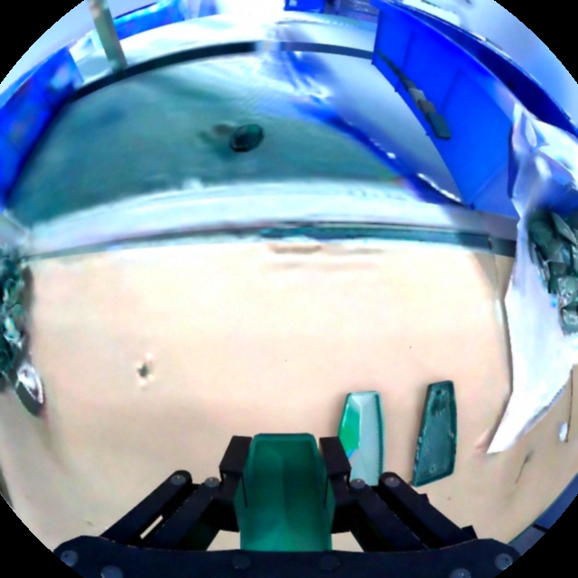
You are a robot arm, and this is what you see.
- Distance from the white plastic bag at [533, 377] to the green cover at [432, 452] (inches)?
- roughly 5.6 in
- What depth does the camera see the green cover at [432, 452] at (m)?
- roughly 0.129 m
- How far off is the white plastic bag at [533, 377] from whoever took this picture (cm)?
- roughly 14.3 cm
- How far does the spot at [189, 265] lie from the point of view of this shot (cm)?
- roughly 16.0 cm
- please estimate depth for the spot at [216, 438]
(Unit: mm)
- roughly 130 mm
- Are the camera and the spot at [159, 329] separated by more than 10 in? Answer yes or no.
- no
